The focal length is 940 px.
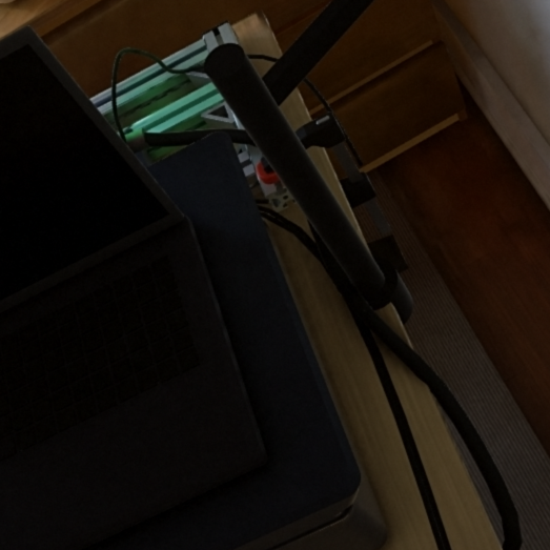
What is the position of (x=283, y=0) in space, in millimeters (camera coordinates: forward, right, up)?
(1466, 13, 428)

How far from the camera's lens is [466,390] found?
1669 mm

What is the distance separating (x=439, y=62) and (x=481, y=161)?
23.9 centimetres

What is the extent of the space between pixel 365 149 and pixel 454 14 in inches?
12.51

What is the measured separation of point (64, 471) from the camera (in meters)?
0.80

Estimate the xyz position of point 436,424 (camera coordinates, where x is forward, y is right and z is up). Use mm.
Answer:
(907, 156, -144)

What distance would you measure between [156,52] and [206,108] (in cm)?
35.4

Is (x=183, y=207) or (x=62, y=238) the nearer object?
(x=62, y=238)

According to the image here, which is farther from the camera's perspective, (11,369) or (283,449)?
(11,369)

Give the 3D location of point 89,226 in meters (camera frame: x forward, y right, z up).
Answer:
(0.842, -0.164, 0.043)

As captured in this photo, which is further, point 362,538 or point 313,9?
point 313,9

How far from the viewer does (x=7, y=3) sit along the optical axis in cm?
137.9

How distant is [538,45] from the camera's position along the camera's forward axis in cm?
133.5

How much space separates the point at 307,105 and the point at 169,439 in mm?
1032

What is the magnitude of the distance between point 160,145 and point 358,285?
0.30 m

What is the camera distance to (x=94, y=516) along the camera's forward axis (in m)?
0.77

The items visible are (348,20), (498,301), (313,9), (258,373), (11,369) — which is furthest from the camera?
(498,301)

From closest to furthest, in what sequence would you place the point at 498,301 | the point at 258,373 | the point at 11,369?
1. the point at 258,373
2. the point at 11,369
3. the point at 498,301

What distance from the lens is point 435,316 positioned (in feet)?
5.75

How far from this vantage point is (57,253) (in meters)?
0.86

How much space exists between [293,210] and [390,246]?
2.251 ft

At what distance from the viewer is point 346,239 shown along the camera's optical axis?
885 millimetres

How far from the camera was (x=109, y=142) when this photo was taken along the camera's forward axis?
779mm
